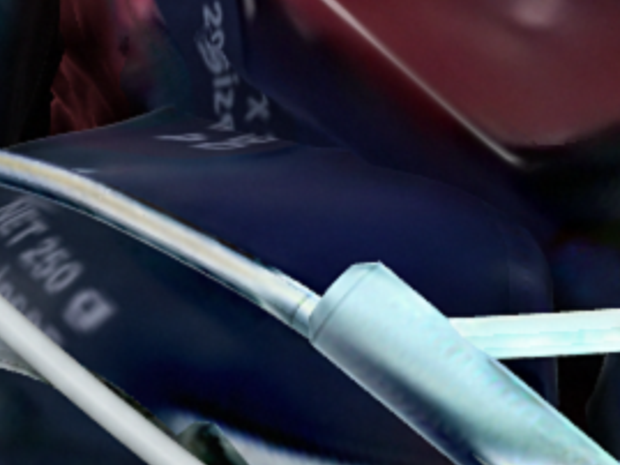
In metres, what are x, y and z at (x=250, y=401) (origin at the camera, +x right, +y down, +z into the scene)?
(-0.007, 0.020, 0.499)

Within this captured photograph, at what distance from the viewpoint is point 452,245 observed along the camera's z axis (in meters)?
0.506

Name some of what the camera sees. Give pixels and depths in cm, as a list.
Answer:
- white charger cord (443, 376): 45.0 cm

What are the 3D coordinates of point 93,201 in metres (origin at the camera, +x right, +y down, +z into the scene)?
(-0.025, -0.004, 0.479)

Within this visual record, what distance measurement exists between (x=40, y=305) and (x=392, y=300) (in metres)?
0.065

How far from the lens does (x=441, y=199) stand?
0.515 m

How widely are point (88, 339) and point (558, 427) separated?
7.3 centimetres

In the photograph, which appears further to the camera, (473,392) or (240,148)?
(240,148)

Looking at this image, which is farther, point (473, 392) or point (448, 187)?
point (448, 187)

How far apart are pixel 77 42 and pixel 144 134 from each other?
4.5cm

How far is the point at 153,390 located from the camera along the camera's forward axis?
1.635 feet

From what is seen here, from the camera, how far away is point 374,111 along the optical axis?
526mm

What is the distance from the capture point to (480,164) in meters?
0.513

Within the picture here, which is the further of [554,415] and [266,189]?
[266,189]

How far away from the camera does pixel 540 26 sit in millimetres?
521

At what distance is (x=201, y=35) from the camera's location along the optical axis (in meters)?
0.558

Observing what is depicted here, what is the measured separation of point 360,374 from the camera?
0.454 metres

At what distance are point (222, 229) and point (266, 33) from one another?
0.147 ft
